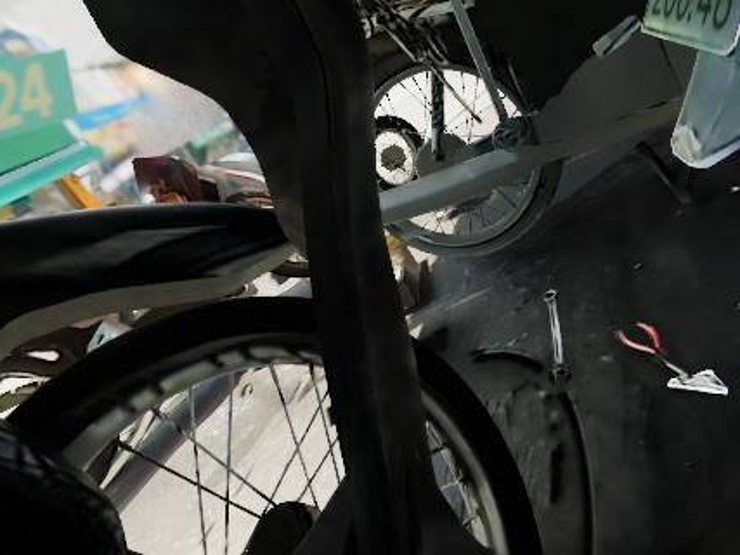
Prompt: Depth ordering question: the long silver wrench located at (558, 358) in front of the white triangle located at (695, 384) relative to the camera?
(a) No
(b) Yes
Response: a

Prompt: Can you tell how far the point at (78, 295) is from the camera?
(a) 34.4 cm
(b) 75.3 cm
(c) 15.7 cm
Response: a

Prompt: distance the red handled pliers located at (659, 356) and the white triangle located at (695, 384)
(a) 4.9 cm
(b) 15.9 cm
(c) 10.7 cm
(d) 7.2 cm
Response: d

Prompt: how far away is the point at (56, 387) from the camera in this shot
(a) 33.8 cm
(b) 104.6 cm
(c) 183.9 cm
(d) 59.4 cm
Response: a

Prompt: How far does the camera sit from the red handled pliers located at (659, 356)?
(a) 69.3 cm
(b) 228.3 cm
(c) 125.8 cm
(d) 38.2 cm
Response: a

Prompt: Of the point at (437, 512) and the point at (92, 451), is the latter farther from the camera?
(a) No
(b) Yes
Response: b

